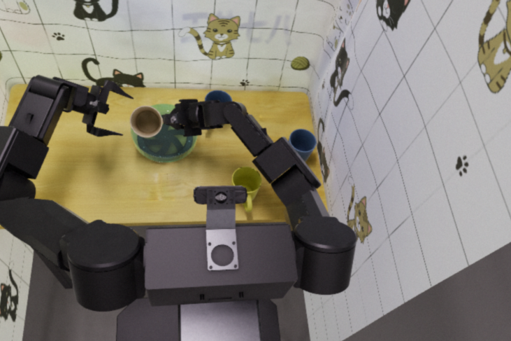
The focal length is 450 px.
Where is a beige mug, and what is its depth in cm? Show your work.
Location: (147, 118)
Edge pixels: (134, 109), (157, 133)
Span in the image = √((157 - 134)² + (133 - 109)²) = 33 px
Real span ≈ 8.9 cm
Distance = focal length · real span / span in the image = 450 · 8.9 / 33 = 121.4 cm
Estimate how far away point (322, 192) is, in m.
1.458
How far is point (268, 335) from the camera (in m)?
1.717
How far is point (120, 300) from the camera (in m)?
0.770
